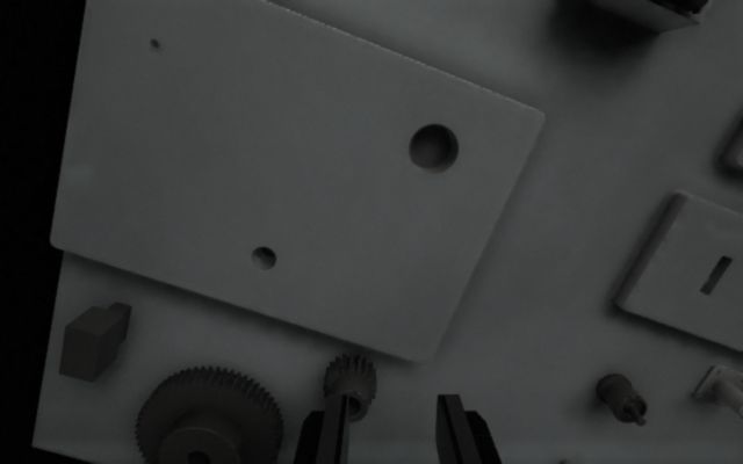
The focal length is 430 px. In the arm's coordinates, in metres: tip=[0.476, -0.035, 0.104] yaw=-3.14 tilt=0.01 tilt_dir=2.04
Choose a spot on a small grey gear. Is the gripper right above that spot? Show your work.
Small grey gear: at (351, 371)
Going straight down, the gripper lands at: (388, 352)
Error right in the image: about -0.016 m
Error up in the image: about -0.002 m
Image right, in the arm's axes = (cos(yaw), sin(yaw)) = (cos(-3.14), sin(-3.14)) = (-1.000, -0.002)
Image up, in the arm's axes = (-sin(yaw), cos(yaw)) = (0.002, -1.000)
Move = error right * image right + error up * image up = -0.016 * (-1.000, -0.002) + (-0.002) * (0.002, -1.000) = (0.016, 0.002) m
Target = tip + move = (0.476, -0.035) + (0.016, 0.002) = (0.492, -0.033) m
Distance to move = sqrt(0.016^2 + 0.002^2) = 0.016 m
Lined up (within 0.02 m)? 0.016 < 0.02, so yes
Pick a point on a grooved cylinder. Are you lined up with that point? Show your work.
Grooved cylinder: at (627, 400)
Going straight down, the gripper lands at: (388, 352)
Error right in the image: about 0.099 m
Error up in the image: about -0.014 m
Image right, in the arm's axes = (cos(yaw), sin(yaw)) = (cos(-3.14), sin(-3.14)) = (-1.000, -0.002)
Image up, in the arm's axes = (-sin(yaw), cos(yaw)) = (0.002, -1.000)
Move = error right * image right + error up * image up = 0.099 * (-1.000, -0.002) + (-0.014) * (0.002, -1.000) = (-0.099, 0.014) m
Target = tip + move = (0.476, -0.035) + (-0.099, 0.014) = (0.377, -0.021) m
Distance to move = sqrt((-0.099)^2 + 0.014^2) = 0.100 m
Lined up (within 0.02 m)? 0.100 >= 0.02, so no
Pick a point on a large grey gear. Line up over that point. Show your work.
Large grey gear: at (193, 414)
Going straight down, the gripper lands at: (388, 352)
Error right in the image: about -0.082 m
Error up in the image: about -0.022 m
Image right, in the arm's axes = (cos(yaw), sin(yaw)) = (cos(-3.14), sin(-3.14)) = (-1.000, -0.002)
Image up, in the arm's axes = (-sin(yaw), cos(yaw)) = (0.002, -1.000)
Move = error right * image right + error up * image up = -0.082 * (-1.000, -0.002) + (-0.022) * (0.002, -1.000) = (0.082, 0.022) m
Target = tip + move = (0.476, -0.035) + (0.082, 0.022) = (0.558, -0.013) m
Distance to move = sqrt(0.082^2 + 0.022^2) = 0.085 m
Lined up before moving (within 0.02 m)? 0.085 >= 0.02, so no
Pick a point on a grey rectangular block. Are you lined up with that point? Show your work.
Grey rectangular block: at (93, 333)
Going straight down, the gripper lands at: (388, 352)
Error right in the image: about -0.107 m
Error up in the image: about 0.025 m
Image right, in the arm's axes = (cos(yaw), sin(yaw)) = (cos(-3.14), sin(-3.14)) = (-1.000, -0.002)
Image up, in the arm's axes = (-sin(yaw), cos(yaw)) = (0.002, -1.000)
Move = error right * image right + error up * image up = -0.107 * (-1.000, -0.002) + 0.025 * (0.002, -1.000) = (0.107, -0.025) m
Target = tip + move = (0.476, -0.035) + (0.107, -0.025) = (0.583, -0.060) m
Distance to move = sqrt(0.107^2 + (-0.025)^2) = 0.110 m
Lined up (within 0.02 m)? 0.110 >= 0.02, so no
